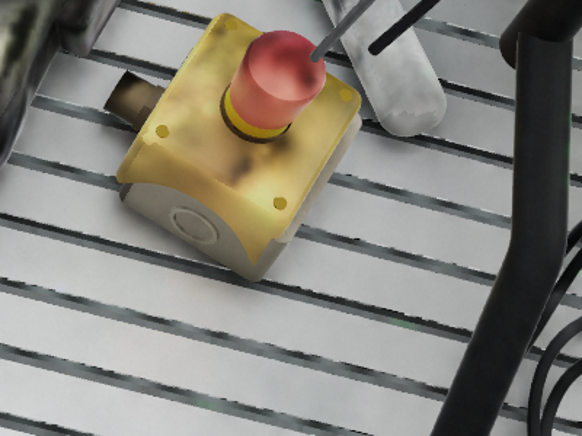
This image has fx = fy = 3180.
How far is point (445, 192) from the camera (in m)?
1.413
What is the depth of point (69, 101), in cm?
138.4
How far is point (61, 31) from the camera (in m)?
1.349
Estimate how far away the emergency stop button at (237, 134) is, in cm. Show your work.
True size ≈ 8.5 cm
Endpoints: (157, 85), (322, 187)
Size in pixels = √((322 − 157)² + (187 − 85)²) = 194 px
Depth = focal length × true size / size in pixels = 3180 × 8.5 / 194 = 139.3 cm
